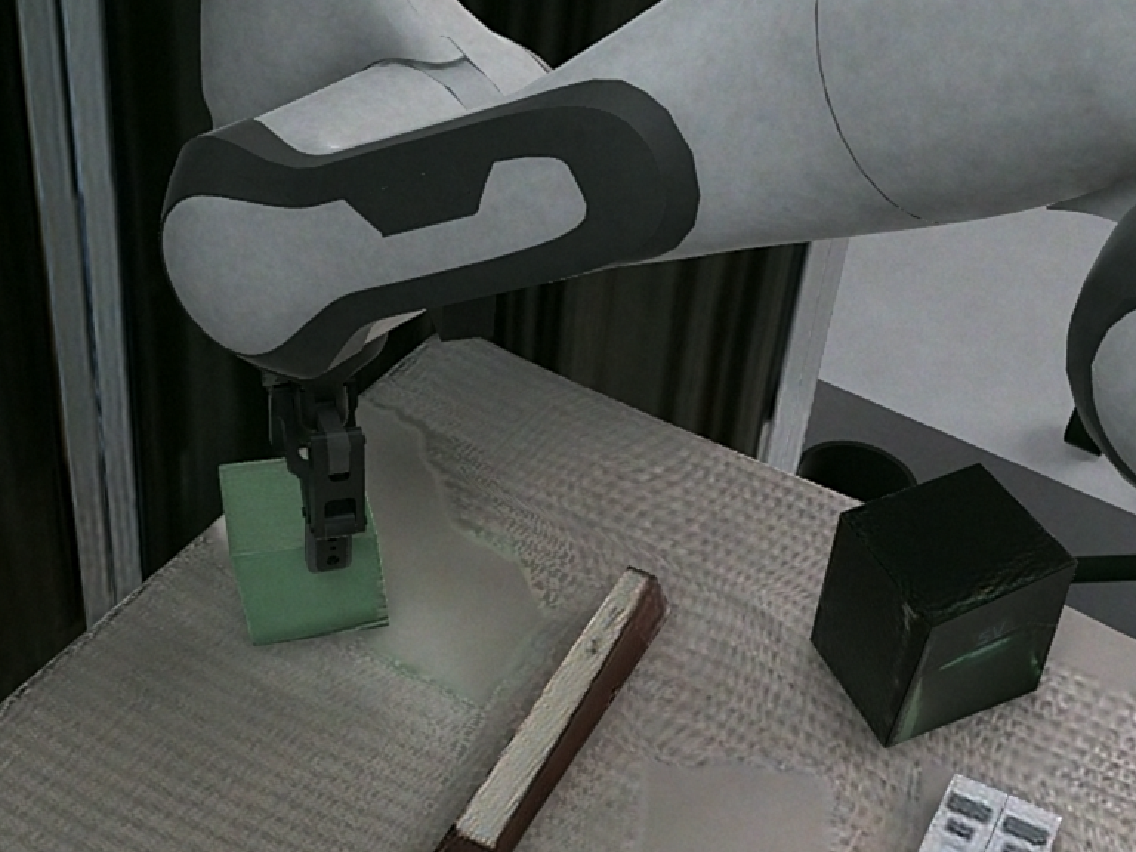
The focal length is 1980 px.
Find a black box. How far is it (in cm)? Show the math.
Location: (905, 582)
Opposite edges: (815, 648), (1068, 551)
Span in the image = sqrt((1068 - 815)^2 + (648 - 551)^2) = 271 px
Real span ≈ 14.9 cm
Depth = focal length * real span / span in the image = 1980 * 14.9 / 271 = 108.9 cm
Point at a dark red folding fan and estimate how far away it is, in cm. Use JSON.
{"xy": [524, 772], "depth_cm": 97.5}
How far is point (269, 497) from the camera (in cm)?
101.7
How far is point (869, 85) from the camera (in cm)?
58.9
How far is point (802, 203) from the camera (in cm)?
63.1
